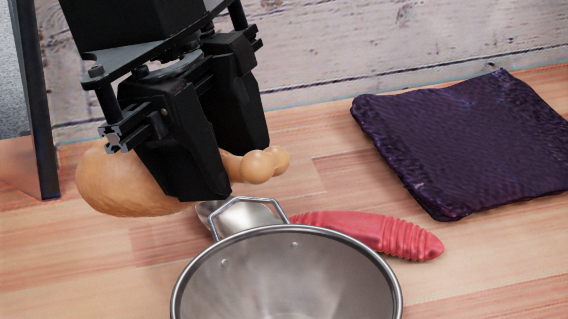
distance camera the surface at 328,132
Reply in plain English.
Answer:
Along the camera's viewing axis, the surface at 328,132 is 59.4 cm out.
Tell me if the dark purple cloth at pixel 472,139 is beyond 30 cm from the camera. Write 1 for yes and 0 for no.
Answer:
1
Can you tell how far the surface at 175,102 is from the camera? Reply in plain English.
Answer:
The camera sees the surface at 175,102 at a depth of 37.3 cm.
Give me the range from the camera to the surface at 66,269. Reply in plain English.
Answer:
The depth of the surface at 66,269 is 50.7 cm.
